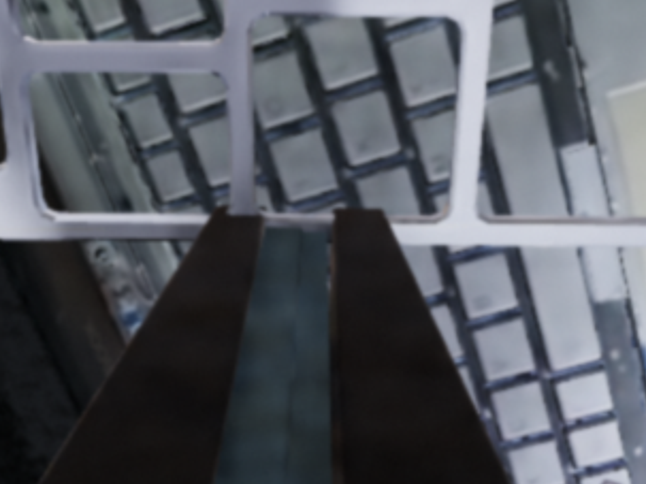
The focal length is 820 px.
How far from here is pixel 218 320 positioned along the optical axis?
0.046m

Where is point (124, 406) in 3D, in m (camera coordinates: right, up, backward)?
(-0.009, -0.008, -0.037)

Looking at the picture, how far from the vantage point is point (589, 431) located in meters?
0.222

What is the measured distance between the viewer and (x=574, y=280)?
20.8cm

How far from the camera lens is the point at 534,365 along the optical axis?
0.216m

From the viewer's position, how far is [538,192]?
201 mm

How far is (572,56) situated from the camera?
0.195 meters

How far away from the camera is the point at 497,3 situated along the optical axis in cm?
18.7

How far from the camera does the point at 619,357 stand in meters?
0.218

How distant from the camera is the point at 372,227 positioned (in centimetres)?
6.2

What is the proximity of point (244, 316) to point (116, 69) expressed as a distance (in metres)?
0.024

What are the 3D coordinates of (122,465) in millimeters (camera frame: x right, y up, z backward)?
(-8, -9, -33)

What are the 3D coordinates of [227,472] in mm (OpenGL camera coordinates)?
(-4, -10, -34)
